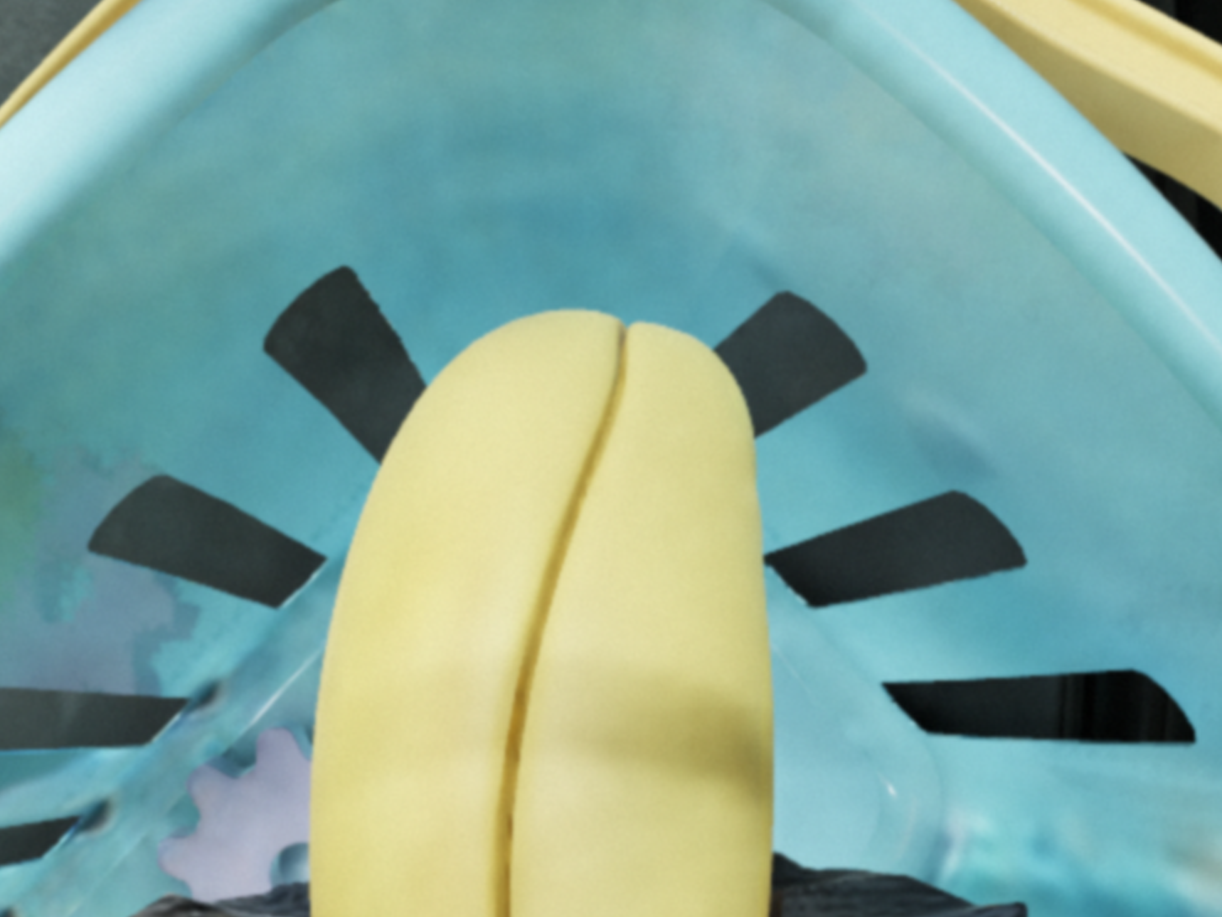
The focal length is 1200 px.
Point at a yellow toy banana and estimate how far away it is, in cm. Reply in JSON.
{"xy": [560, 693], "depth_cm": 7.0}
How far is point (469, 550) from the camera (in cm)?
7.5
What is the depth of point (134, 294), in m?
0.104
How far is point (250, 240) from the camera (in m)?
0.112
